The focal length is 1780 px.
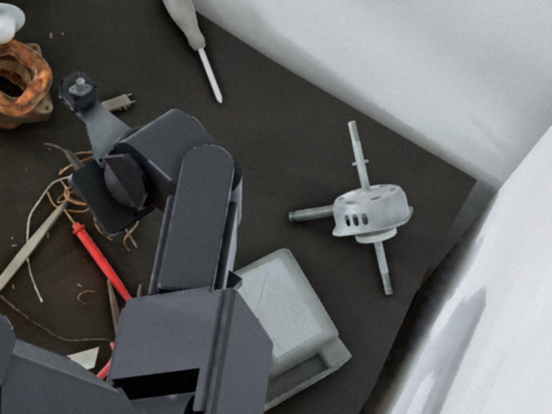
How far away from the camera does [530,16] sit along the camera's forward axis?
5.376 feet

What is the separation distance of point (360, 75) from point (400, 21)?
124 mm

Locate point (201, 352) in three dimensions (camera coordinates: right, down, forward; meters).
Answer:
(-0.055, 0.108, 1.319)

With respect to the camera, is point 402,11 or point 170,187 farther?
point 402,11

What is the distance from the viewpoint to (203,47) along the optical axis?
183.8cm

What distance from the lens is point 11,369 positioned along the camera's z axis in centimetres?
107.2

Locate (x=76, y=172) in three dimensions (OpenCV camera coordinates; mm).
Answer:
(-175, -30, 1564)

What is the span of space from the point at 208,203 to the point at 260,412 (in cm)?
17.9

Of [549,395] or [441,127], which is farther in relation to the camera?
[441,127]

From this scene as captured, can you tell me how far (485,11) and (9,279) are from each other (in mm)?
517

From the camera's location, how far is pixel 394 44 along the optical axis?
5.831ft

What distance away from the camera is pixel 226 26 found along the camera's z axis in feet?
6.22

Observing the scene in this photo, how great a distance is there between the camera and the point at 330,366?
5.636 feet

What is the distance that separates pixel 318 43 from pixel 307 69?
5.6 centimetres

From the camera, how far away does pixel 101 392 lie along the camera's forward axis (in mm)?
1173

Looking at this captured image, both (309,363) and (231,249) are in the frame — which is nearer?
(231,249)

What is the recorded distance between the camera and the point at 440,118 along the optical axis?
6.063 ft
